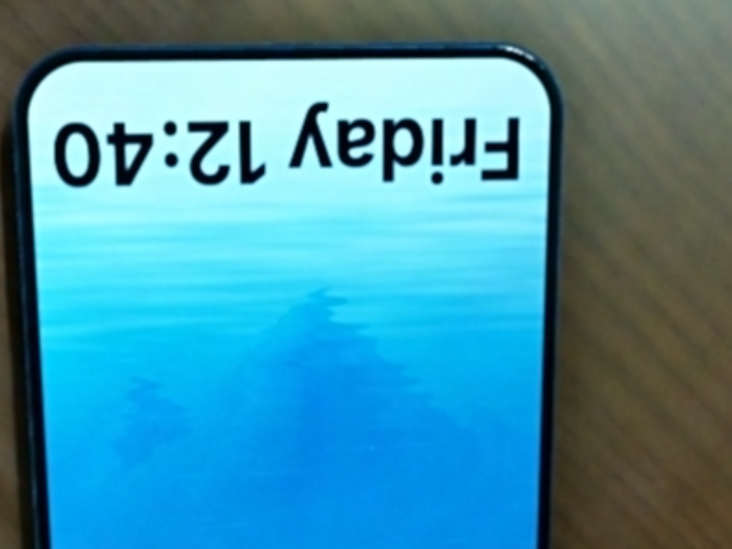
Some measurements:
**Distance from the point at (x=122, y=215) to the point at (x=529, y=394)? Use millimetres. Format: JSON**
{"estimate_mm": 63}

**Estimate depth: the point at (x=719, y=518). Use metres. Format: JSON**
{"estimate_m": 0.197}

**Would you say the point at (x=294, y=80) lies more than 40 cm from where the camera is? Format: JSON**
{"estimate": false}

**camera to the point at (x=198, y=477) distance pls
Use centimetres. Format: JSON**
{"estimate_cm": 18.0}

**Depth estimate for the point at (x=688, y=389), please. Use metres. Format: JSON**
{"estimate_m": 0.193}

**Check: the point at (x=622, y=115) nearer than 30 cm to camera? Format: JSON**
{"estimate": true}

